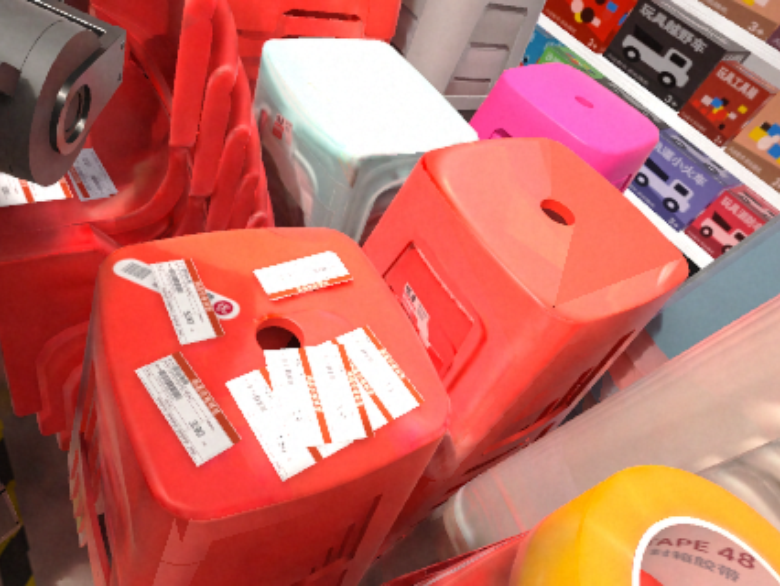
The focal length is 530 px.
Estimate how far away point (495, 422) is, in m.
0.626
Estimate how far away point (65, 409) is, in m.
0.746
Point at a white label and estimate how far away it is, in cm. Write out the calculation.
Location: (337, 405)
Edge pixels: (320, 397), (358, 386)
Size in the image = √((358 − 320)² + (397 − 386)²) = 40 px
Real size ≈ 3.6 cm
Distance from the camera = focal length × real size ÷ size in the image = 530 × 3.6 ÷ 40 = 47.7 cm
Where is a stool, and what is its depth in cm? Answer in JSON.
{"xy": [462, 195], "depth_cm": 59.3}
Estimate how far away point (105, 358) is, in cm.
42.5
